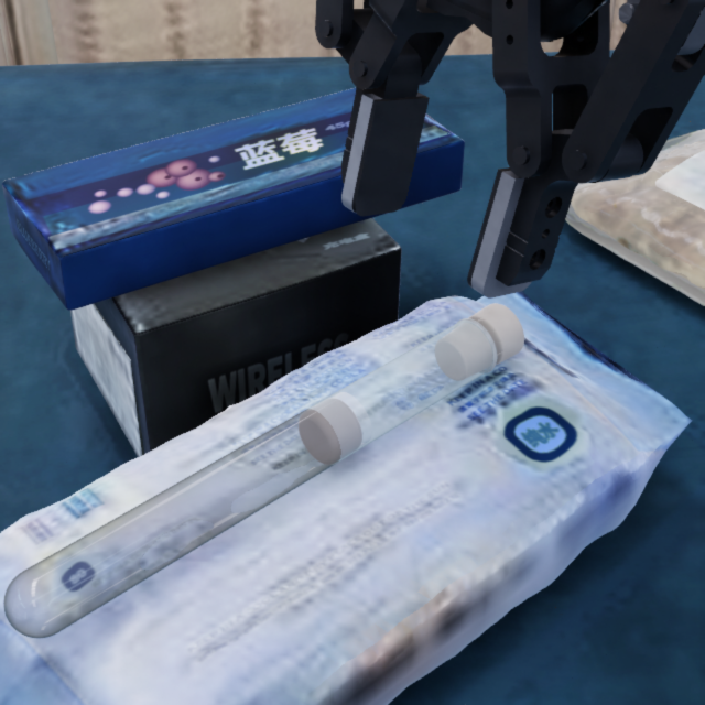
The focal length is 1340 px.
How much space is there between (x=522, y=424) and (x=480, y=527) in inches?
1.85

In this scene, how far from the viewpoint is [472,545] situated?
0.419 meters

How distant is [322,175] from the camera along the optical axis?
49.5 cm

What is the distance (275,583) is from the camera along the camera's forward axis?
0.398 metres

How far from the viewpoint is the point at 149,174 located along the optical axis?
0.495 m

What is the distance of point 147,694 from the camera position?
1.224 ft

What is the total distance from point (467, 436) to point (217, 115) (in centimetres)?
34.5

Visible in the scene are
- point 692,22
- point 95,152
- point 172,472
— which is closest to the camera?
point 692,22

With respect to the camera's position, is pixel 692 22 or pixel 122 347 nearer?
pixel 692 22

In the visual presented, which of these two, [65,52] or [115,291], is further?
[65,52]

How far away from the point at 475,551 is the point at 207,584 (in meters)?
0.084

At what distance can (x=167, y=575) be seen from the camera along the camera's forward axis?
399 mm

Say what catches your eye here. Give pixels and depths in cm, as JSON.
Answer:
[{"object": "clear test tube", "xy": [257, 483], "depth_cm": 40.7}, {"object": "dark blue long box", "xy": [152, 198], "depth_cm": 48.2}]

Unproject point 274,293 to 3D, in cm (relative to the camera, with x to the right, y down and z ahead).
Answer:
(-2.8, -2.1, 47.8)

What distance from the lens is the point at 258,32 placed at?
93.3 cm

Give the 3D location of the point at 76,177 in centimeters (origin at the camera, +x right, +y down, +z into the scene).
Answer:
(-10.1, -6.4, 49.3)

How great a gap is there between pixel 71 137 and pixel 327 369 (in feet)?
0.986

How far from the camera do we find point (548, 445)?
45.1 cm
